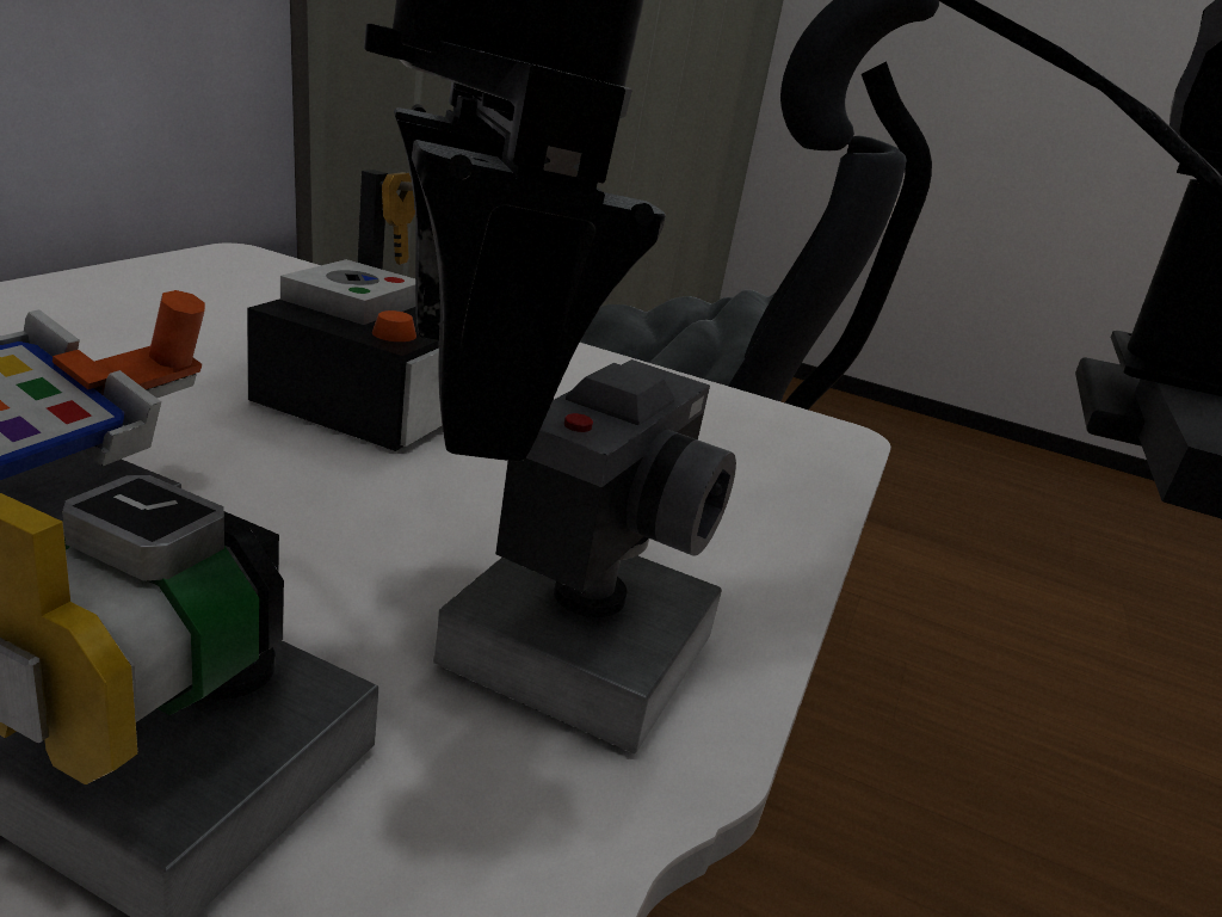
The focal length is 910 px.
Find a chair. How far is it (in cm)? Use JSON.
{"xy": [724, 332], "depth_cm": 169.5}
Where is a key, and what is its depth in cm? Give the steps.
Pixel: (401, 210)
Opposite edges: (396, 173), (402, 263)
Size in pixels = √((402 − 396)² + (263 − 173)²) = 90 px
Actual size ≈ 5.4 cm
Depth = focal length × actual size / size in pixels = 910 × 5.4 / 90 = 54.6 cm
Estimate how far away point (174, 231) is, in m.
0.802
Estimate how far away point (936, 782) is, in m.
1.412
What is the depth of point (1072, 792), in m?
1.443
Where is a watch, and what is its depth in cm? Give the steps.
Pixel: (221, 598)
Opposite edges: (117, 478), (230, 678)
Size in pixels = √((230 − 117)² + (678 − 478)²) = 230 px
Actual size ≈ 6.0 cm
Depth = focal length × actual size / size in pixels = 910 × 6.0 / 230 = 23.7 cm
